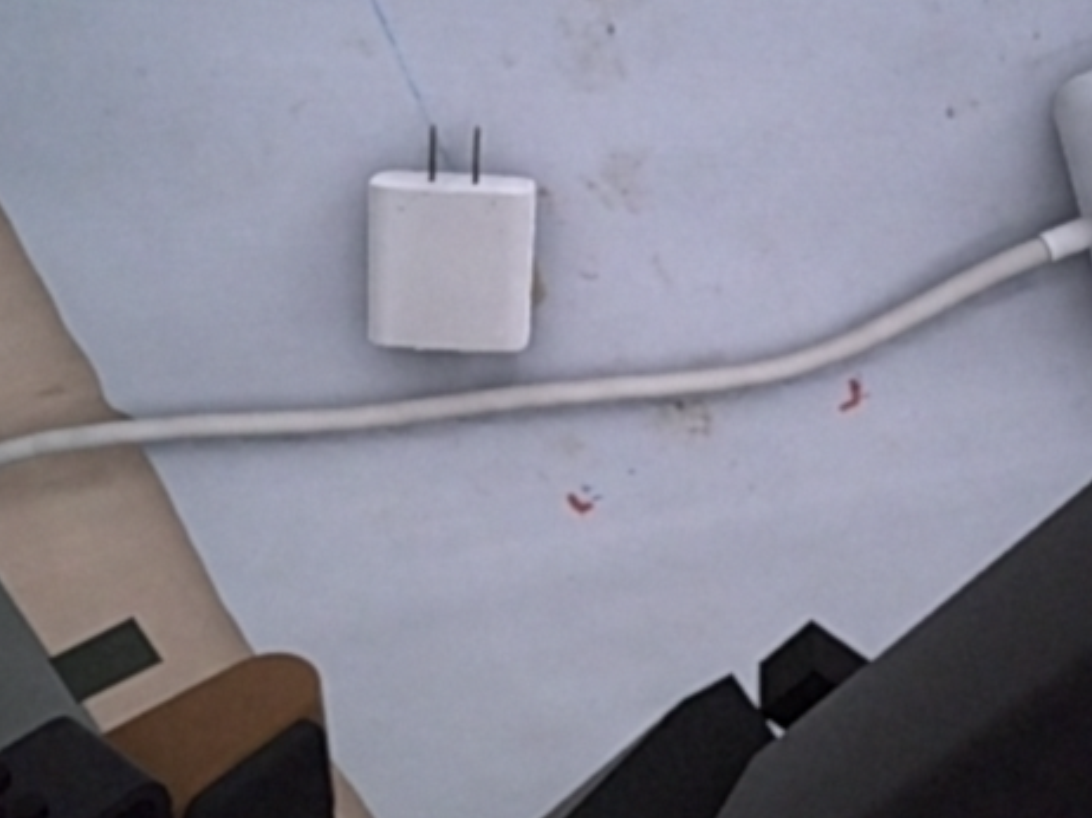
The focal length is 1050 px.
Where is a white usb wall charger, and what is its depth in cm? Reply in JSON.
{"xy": [476, 232], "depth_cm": 29.8}
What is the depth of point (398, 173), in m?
0.315
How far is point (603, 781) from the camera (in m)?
0.049
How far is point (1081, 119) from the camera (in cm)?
29.9
